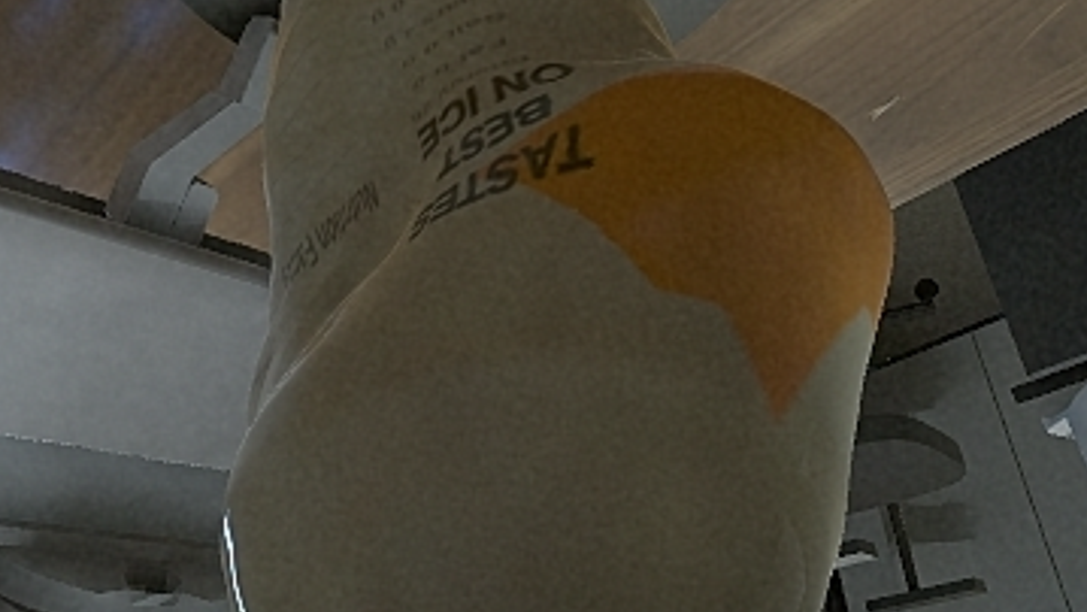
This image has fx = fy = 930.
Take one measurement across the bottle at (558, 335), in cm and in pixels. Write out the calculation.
Actual span ≈ 7.0 cm
Endpoints: (270, 308), (865, 364)
Span in pixels = √((865 - 270)² + (364 - 308)²) = 598 px
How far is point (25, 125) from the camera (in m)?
0.289
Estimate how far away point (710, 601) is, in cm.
7.3
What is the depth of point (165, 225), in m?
0.175
